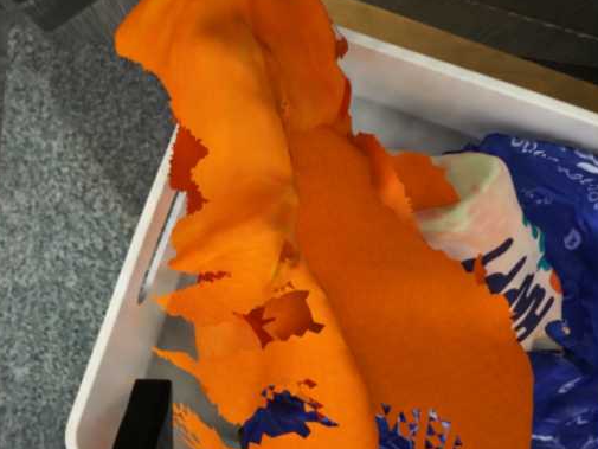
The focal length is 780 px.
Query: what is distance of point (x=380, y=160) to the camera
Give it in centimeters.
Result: Estimated at 40.9 cm.
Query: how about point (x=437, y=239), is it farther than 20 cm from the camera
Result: yes
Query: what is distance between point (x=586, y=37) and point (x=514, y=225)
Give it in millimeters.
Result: About 538 mm, straight-line.
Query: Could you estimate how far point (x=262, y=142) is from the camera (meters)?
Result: Its depth is about 0.329 m.
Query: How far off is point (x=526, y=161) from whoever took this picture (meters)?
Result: Maybe 0.507 m.
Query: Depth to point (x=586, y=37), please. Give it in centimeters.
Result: 91.4 cm from the camera.
